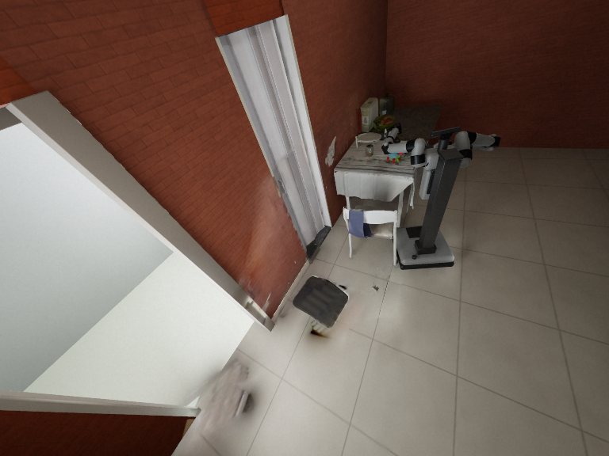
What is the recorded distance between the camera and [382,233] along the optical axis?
77.85 inches

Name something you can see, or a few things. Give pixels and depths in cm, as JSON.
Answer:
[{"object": "large white box", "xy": [366, 123], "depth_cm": 266.2}, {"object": "white chair", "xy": [388, 226], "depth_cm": 201.6}]

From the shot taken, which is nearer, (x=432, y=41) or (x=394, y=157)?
(x=394, y=157)

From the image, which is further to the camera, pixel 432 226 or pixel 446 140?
pixel 432 226

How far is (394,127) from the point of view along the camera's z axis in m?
1.777

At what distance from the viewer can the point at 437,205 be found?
1.567 metres

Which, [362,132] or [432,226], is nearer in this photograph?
[432,226]

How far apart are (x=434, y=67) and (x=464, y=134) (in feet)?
7.437

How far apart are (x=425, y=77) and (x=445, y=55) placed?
301mm

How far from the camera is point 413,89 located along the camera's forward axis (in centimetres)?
314.4

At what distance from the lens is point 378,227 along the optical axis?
6.661 feet

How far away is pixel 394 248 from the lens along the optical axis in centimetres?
204.3

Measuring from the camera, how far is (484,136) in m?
1.431

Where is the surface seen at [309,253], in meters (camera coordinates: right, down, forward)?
(0.065, 0.325, 2.555)

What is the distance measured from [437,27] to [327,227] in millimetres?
2899

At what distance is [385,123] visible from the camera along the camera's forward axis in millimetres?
2669

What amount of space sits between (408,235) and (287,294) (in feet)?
4.795

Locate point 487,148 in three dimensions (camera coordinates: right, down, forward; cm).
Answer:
(136.2, -59.4, 151.1)
